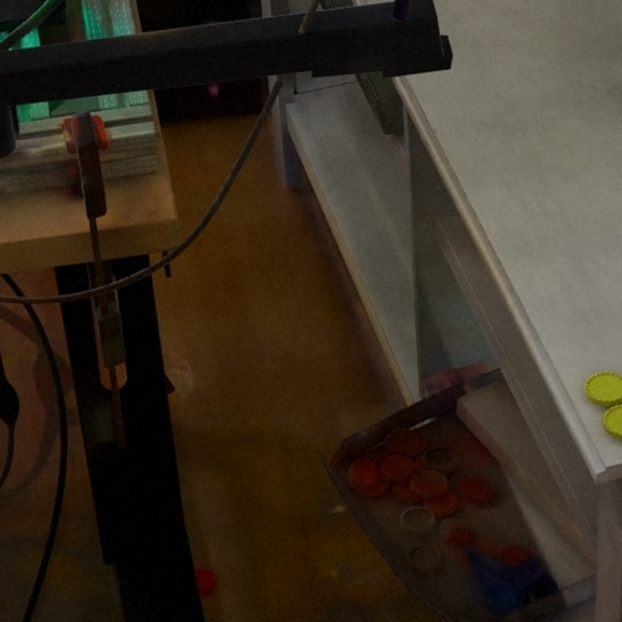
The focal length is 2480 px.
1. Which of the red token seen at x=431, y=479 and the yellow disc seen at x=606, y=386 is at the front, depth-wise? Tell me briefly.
The closer one is the yellow disc.
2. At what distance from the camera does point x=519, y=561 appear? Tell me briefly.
2.23 m.
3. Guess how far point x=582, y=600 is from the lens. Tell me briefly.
Close to 2.19 m.
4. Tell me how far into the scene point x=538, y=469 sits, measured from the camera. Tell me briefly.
Looks like 2.29 m.
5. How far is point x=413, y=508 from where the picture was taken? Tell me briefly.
Roughly 2.28 m from the viewpoint.
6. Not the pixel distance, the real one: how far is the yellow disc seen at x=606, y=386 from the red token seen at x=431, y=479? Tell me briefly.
Somewhere around 0.53 m.
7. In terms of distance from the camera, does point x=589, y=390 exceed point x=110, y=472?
nope
